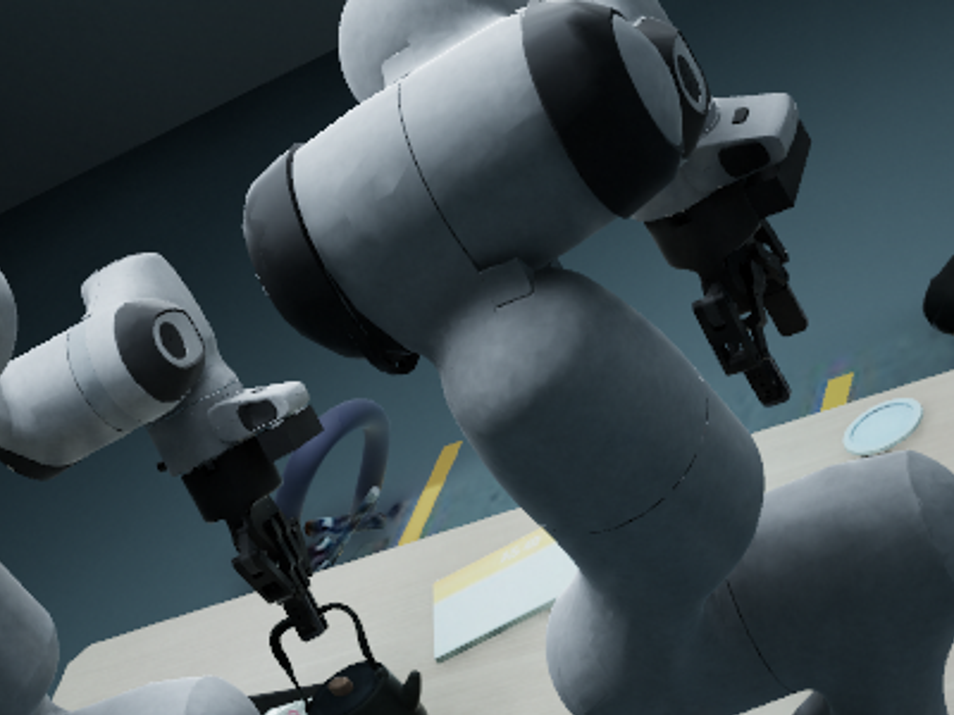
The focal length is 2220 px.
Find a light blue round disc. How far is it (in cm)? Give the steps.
Location: (888, 430)
Opposite edges: (844, 446), (922, 407)
Size in pixels = sqrt((922 - 844)^2 + (446 - 407)^2) = 87 px
True size ≈ 7.7 cm
Depth = focal length * true size / size in pixels = 2220 * 7.7 / 87 = 196.5 cm
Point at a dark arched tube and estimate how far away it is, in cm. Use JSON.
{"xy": [370, 415], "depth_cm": 379.2}
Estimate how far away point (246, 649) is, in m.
2.381
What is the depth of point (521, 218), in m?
1.014
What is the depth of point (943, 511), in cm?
116.7
